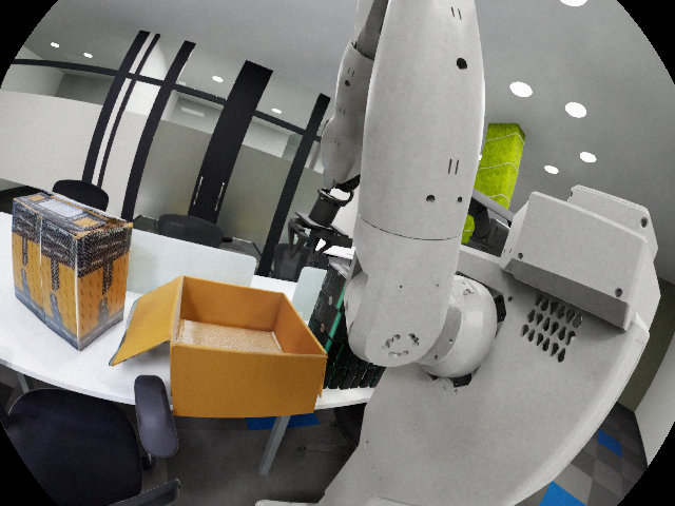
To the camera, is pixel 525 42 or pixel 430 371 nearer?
pixel 430 371

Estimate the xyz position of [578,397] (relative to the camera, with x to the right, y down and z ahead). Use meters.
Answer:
(0.234, 0.141, 0.145)

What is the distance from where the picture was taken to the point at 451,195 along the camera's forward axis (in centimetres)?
19.7

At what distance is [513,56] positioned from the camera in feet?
3.31

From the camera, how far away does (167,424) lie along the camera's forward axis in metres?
0.41

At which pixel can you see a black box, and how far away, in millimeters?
[333,276], 901 millimeters

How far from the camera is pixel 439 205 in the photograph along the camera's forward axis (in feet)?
0.65

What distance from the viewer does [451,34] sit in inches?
5.32

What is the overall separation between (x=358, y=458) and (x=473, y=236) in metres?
0.55

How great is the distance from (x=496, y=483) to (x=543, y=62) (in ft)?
6.22

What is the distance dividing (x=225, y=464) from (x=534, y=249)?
151.5 centimetres

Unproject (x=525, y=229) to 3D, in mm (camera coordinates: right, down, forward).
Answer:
(213, -27, 240)

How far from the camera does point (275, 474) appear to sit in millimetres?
985

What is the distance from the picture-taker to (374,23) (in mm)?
202

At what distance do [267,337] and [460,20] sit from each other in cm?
115.2

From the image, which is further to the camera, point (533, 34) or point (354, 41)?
point (533, 34)

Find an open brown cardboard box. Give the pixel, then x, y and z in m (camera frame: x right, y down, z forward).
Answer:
(263, 388), at (-0.203, 0.370, 0.625)

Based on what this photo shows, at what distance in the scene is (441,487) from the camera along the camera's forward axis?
0.791ft

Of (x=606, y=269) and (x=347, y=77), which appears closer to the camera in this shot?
(x=606, y=269)

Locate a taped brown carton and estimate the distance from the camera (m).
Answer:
(65, 241), 0.412 m
